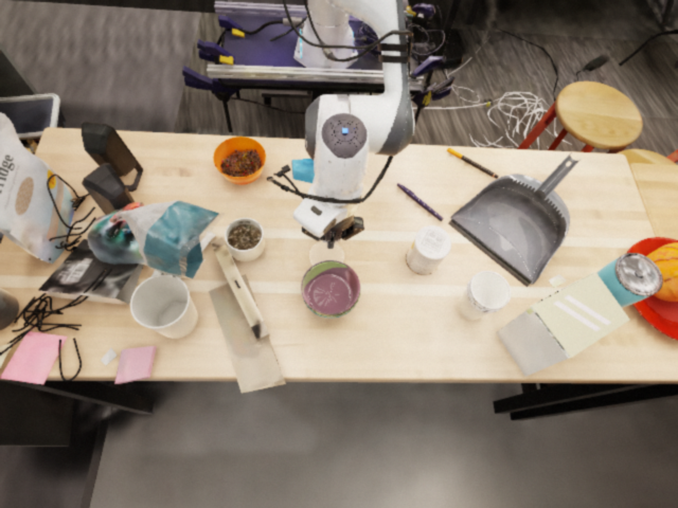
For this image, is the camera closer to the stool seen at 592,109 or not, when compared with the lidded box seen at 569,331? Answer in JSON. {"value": false}
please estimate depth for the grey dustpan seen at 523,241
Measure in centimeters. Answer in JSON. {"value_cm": 97.6}
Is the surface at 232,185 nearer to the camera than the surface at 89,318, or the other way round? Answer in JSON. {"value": "surface at 89,318"}
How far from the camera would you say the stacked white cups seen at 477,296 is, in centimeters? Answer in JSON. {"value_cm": 88.9}
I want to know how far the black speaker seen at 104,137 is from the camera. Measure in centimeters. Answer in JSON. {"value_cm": 82.6}
